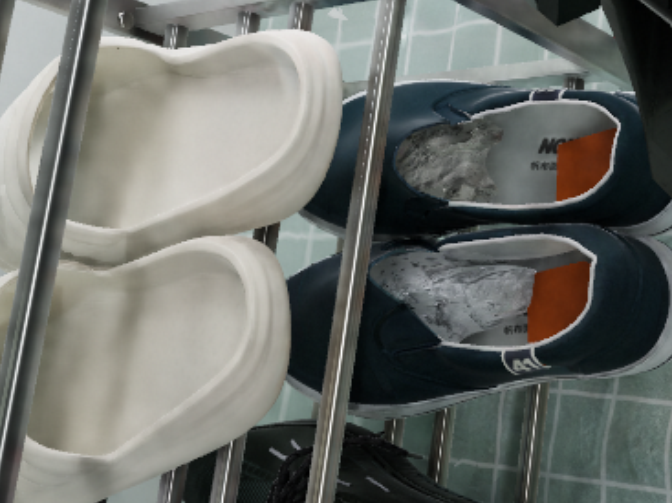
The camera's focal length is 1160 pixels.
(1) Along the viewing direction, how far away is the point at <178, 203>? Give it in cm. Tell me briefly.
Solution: Roughly 55.8 centimetres.
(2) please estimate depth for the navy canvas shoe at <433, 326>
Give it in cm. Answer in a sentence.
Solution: I'd estimate 59.3 centimetres.
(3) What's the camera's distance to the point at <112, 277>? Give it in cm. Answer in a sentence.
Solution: I'd say 56.6 centimetres.
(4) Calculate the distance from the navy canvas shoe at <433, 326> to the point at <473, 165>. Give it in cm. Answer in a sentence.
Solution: I'd say 8.7 centimetres.
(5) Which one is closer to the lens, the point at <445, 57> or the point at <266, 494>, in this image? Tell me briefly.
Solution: the point at <266, 494>
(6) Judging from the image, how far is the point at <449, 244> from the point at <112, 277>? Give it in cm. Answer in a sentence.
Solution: They're about 15.9 centimetres apart.
